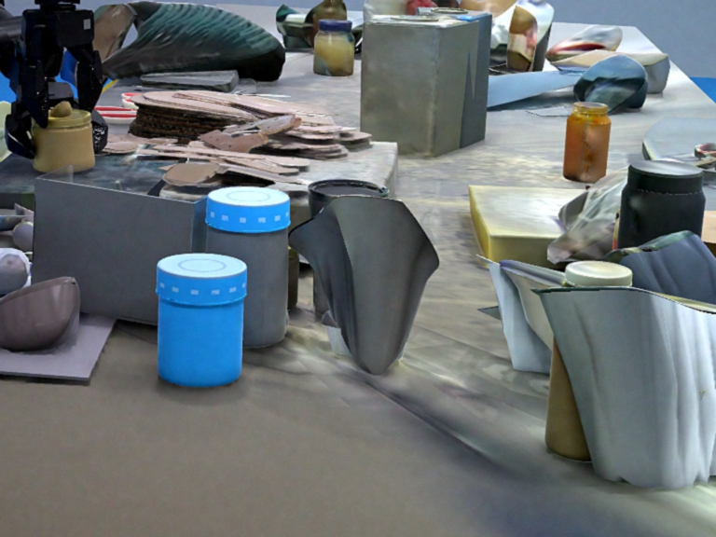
What depth does the camera see the jar lid at <57, 114> at? Answer in a sentence.
From the viewpoint of this photo, the jar lid at <57, 114> is 2.24 meters away.
Which is at less depth: the square tin at <392, 102> or the blue tub at <203, 342>? Answer in a sentence.
Weighing the square tin at <392, 102> against the blue tub at <203, 342> for camera distance, the nearer is the blue tub.
Need depth of the spot at pixel <113, 127> from the camera. Answer in a sentence.
The spot at pixel <113, 127> lies at roughly 2.76 meters from the camera.
The spot at pixel <158, 83> and the spot at pixel <527, 338>: which of them is farther from the lens? Answer in a sentence.
Of the spot at pixel <158, 83> and the spot at pixel <527, 338>, the more remote from the camera is the spot at pixel <158, 83>.
